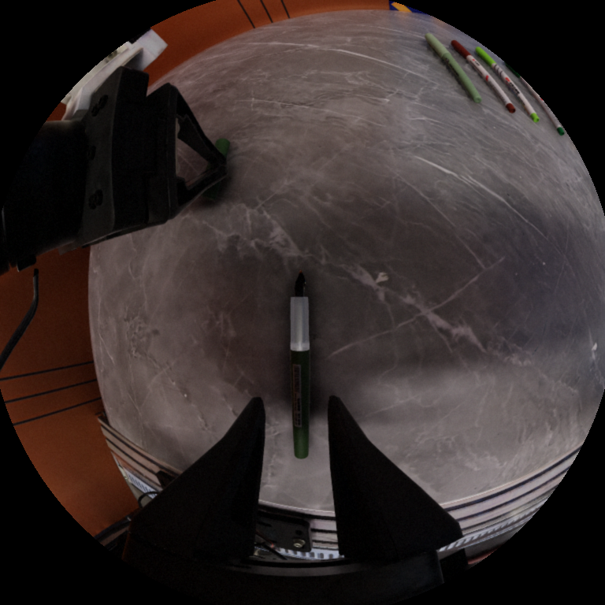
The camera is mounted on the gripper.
Going straight from the surface at <413, 416> to the pen at <301, 400> covers 3 inches.
The estimated depth of the pen at <301, 400> from the camera is 5 inches.
Weighing the surface at <401, 484> against the surface at <224, 286> for camera distance, the nearer is the surface at <401, 484>.
The actual distance between the surface at <401, 484> and the surface at <517, 277> is close to 6 inches.
